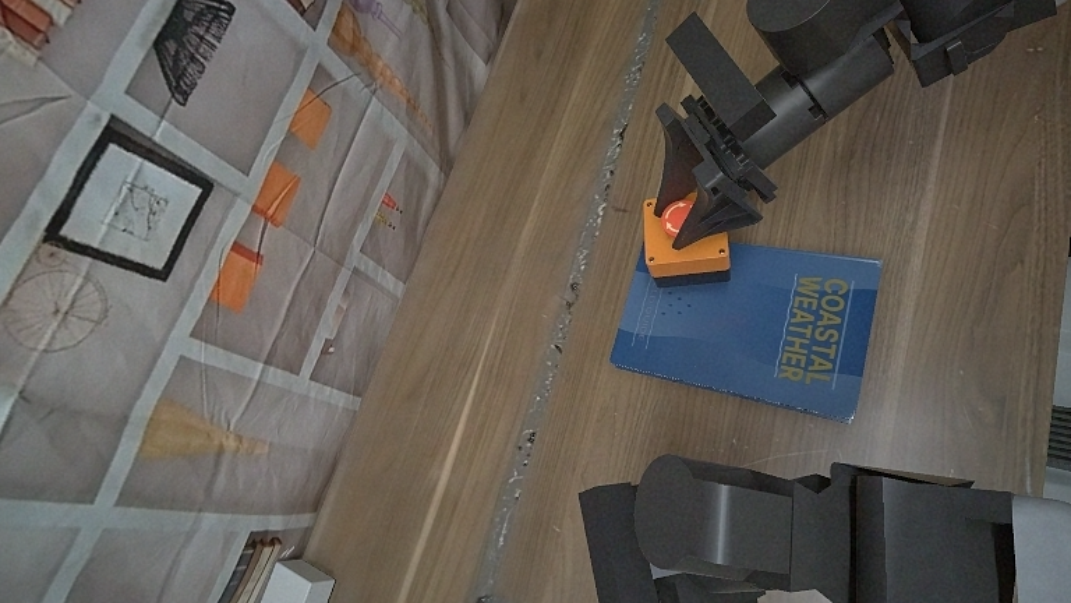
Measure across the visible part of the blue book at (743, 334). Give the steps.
Real size ≈ 16.5 cm
Edge pixels: (730, 394), (765, 245)
Apparent size = √((765 - 730)² + (394 - 245)²) = 153 px
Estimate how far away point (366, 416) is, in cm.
76.2
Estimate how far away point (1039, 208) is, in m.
0.515
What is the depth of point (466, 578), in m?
0.625
